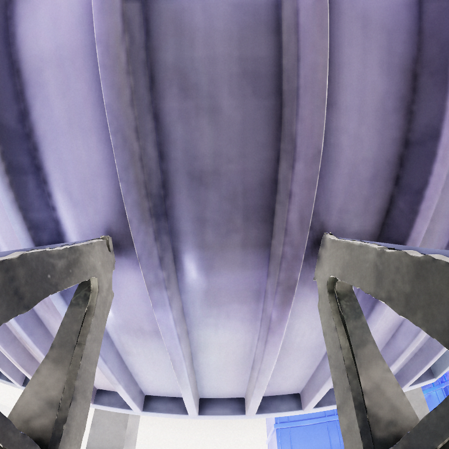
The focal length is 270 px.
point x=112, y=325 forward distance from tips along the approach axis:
1.2 cm
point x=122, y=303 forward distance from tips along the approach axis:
1.0 cm
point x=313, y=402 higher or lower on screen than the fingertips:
lower
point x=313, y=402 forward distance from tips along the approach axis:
0.8 cm
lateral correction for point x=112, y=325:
left
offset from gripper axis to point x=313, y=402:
right: 5.7 cm, down: 11.0 cm
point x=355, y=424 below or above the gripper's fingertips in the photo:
below
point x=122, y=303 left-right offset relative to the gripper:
left: 3.6 cm
